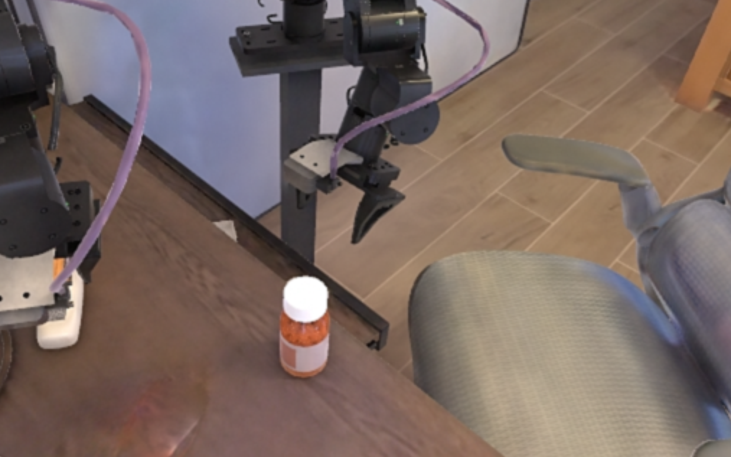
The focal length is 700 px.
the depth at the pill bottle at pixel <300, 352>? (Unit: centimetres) 64.8
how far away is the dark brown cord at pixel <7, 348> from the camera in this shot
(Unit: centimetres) 66.8
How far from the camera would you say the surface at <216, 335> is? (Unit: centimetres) 70.8
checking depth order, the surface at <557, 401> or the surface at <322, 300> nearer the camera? surface at <322, 300>
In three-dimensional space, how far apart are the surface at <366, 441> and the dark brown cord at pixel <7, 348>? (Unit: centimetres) 35.6
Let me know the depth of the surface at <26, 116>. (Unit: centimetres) 49.3
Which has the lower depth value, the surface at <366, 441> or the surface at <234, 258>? surface at <366, 441>
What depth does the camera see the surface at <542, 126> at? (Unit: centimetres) 235.4
